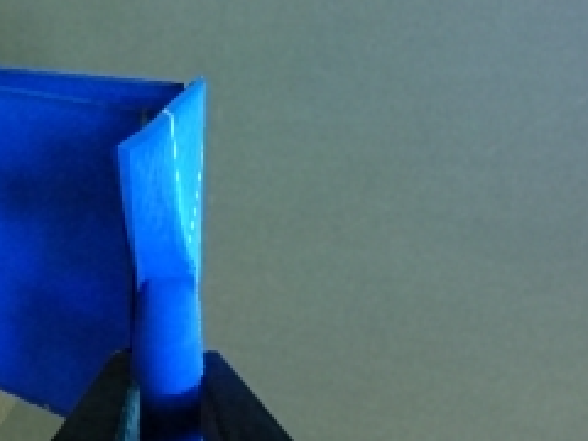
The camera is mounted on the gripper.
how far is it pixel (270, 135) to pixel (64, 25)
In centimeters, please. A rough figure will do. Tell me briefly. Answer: Close to 19 cm.
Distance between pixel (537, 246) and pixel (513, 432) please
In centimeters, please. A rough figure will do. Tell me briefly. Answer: Around 17 cm, point to point.
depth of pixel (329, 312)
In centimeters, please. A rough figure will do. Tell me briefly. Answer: Roughly 44 cm.
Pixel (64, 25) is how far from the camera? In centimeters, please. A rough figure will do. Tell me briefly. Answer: I'd say 32 cm.
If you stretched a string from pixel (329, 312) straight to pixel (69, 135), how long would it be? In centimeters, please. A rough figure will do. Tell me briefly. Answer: Just about 32 cm.
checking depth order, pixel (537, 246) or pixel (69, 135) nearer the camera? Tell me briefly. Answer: Pixel (69, 135), I think.
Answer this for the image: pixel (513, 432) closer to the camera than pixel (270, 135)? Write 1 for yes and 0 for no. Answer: 0
